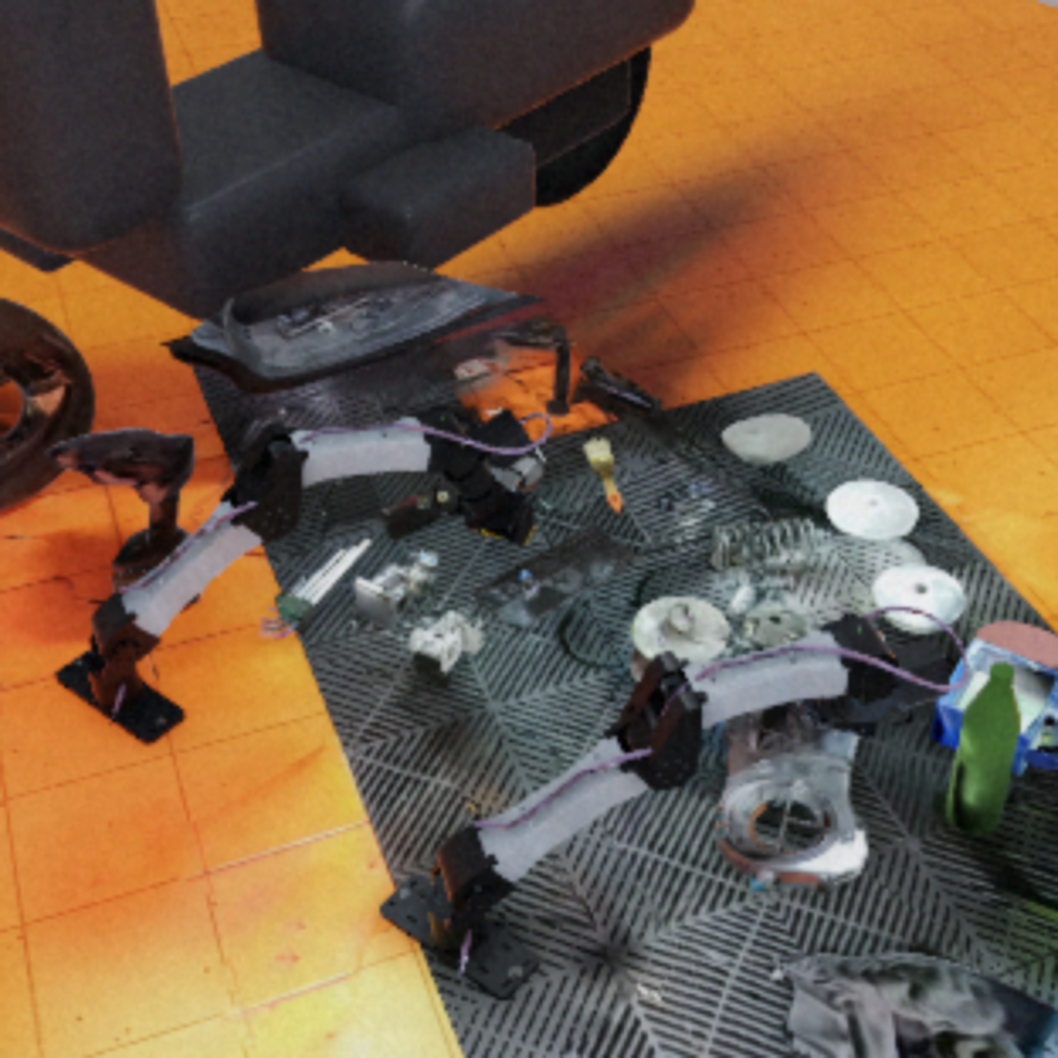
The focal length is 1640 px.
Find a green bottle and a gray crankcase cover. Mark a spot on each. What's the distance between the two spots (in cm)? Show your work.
Green bottle: pixel (968, 798), depth ≈ 200.6 cm
Gray crankcase cover: pixel (818, 778), depth ≈ 208.4 cm
Offset across the image ≈ 17.3 cm
Depth offset = 208.4 − 200.6 = 7.8 cm
Total distance = √(offset across the image² + depth offset²) = √(17.3² + 7.8²) = 19.0 cm
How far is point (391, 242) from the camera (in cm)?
250.7
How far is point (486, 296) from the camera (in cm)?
239.8
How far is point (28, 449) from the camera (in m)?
2.451
